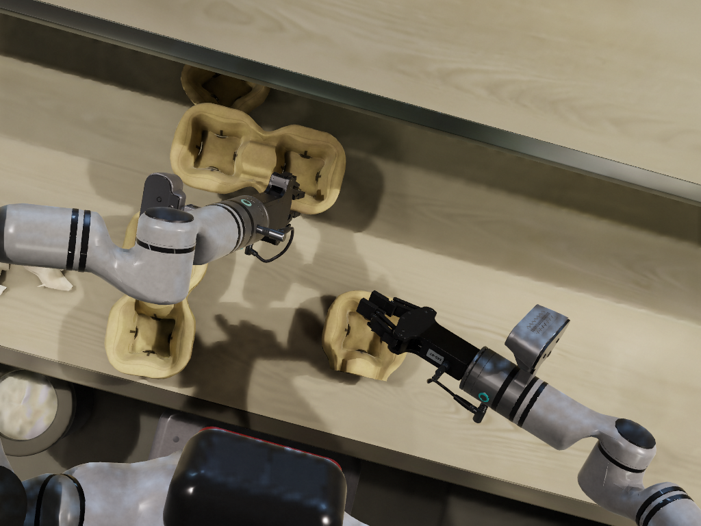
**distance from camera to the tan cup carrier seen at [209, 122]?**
4.0 feet

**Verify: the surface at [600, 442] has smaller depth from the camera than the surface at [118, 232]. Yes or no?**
yes

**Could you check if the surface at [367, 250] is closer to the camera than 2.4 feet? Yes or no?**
no

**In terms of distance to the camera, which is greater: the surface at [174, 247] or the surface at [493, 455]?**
the surface at [493, 455]

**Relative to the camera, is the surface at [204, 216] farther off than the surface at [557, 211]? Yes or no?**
no

